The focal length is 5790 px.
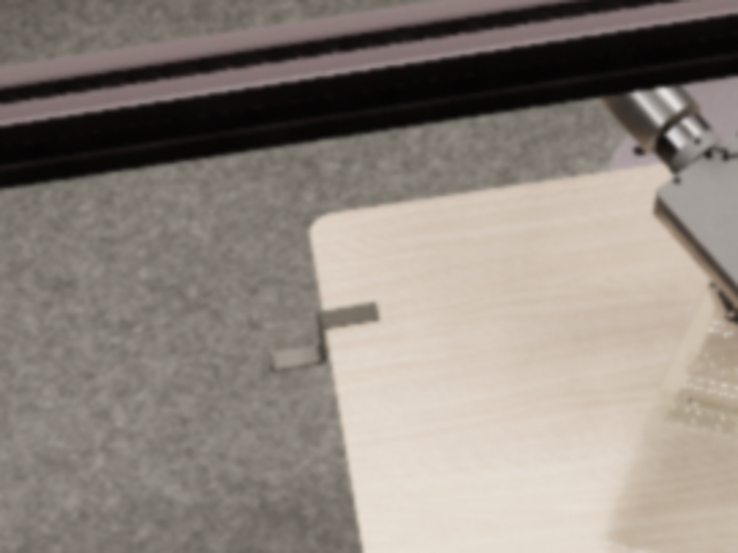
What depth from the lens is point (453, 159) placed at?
5.40m

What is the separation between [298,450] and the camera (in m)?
5.15

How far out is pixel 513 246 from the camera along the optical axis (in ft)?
14.47

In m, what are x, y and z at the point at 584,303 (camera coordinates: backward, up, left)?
(-4.361, -0.020, -0.162)

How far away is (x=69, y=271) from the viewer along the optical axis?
5.34 metres

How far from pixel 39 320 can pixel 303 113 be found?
8.895ft

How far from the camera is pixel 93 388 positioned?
5225 millimetres

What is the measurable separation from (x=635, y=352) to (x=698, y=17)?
174.8 cm

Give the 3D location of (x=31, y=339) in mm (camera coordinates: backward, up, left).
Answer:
(-5277, -57, 307)

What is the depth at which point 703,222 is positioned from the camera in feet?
13.31

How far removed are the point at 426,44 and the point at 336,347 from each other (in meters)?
1.78

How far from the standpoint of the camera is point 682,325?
170.69 inches

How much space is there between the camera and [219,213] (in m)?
5.37

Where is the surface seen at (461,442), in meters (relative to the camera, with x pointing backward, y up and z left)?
(-4.268, -0.122, -0.068)

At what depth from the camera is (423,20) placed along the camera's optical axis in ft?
8.51
